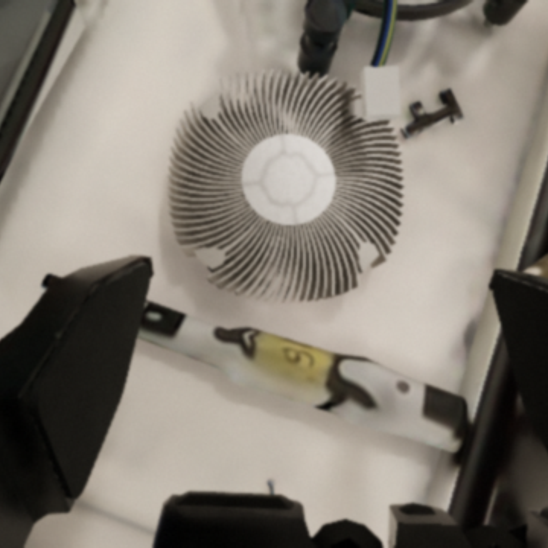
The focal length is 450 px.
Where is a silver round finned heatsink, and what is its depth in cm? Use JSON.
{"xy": [232, 166], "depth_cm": 15.8}
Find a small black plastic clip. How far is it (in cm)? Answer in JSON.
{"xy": [452, 110], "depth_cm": 18.4}
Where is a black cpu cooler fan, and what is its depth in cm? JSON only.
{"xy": [315, 52], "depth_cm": 16.4}
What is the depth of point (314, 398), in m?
0.153
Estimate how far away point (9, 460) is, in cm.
6.3
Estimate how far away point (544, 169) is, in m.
0.172
